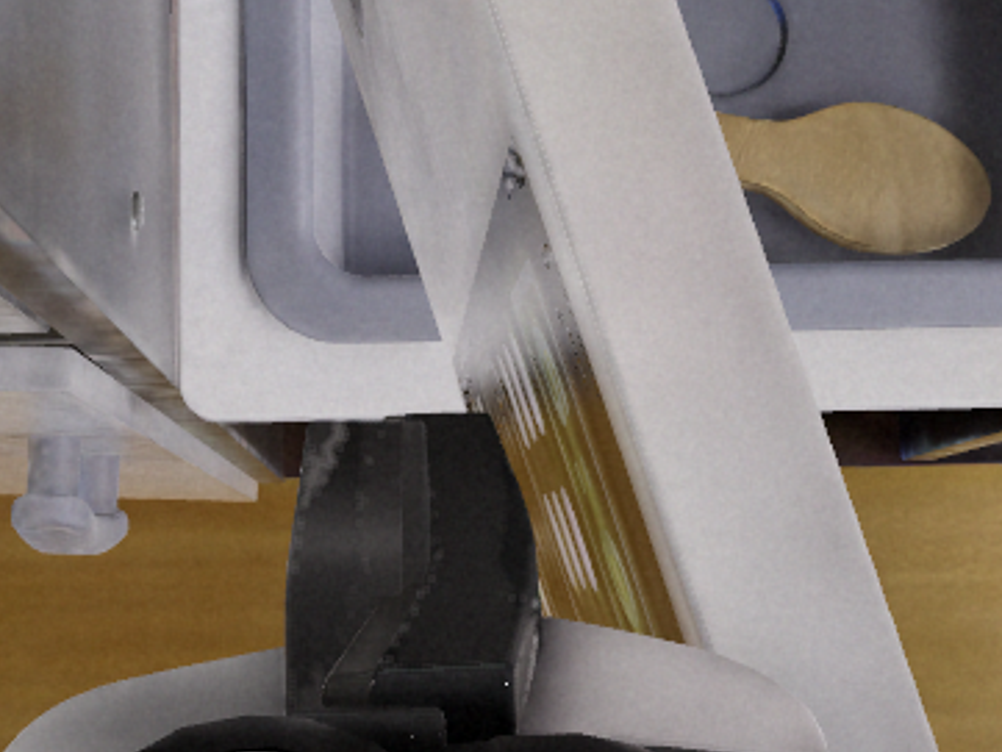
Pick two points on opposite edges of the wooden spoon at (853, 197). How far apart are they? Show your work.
Actual size ~ 4.0 cm
Endpoints: (853, 103), (853, 249)
Size in pixels = 249 - 103 = 146 px
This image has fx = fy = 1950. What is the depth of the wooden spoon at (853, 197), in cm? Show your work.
Depth = focal length * actual size / size in pixels = 1950 * 4.0 / 146 = 53.4 cm
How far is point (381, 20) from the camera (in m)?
0.178
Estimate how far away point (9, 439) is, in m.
0.527
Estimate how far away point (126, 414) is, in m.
0.466
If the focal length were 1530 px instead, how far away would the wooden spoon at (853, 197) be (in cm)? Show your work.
Depth = focal length * actual size / size in pixels = 1530 * 4.0 / 146 = 41.9 cm
